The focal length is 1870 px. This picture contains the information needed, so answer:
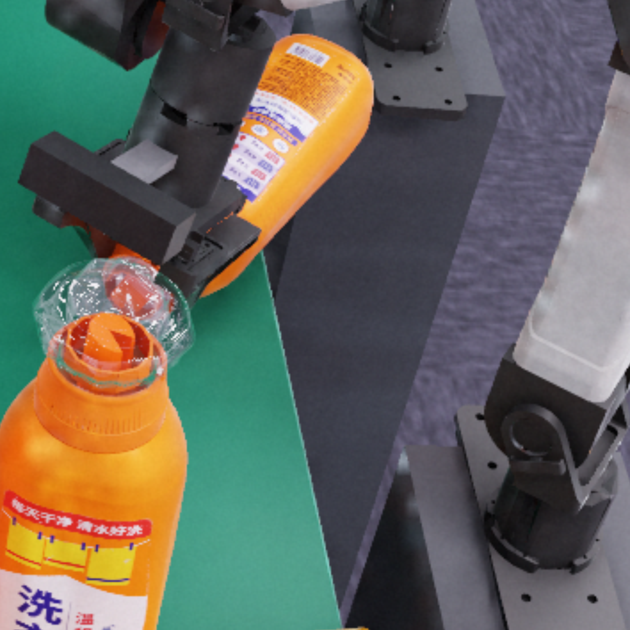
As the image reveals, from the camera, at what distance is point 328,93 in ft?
4.122

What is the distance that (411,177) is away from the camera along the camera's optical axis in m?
1.475

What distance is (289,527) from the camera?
3.535 ft

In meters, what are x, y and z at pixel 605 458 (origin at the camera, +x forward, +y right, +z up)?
(1.058, 0.164, -0.081)

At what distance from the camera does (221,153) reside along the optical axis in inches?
40.83

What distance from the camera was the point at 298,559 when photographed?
3.483 feet

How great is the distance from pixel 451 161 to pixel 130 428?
2.454 ft

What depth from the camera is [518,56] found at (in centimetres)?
279.9

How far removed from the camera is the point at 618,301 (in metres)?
0.957

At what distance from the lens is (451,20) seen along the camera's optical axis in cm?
149.1

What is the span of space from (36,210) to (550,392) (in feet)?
0.992

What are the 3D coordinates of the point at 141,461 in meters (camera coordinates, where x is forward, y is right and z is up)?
(0.774, -0.072, -0.061)

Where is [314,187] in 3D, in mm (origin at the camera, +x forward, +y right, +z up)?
(1241, -1, 84)

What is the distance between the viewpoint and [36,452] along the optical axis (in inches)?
30.37

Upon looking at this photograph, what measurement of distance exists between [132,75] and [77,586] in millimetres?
618
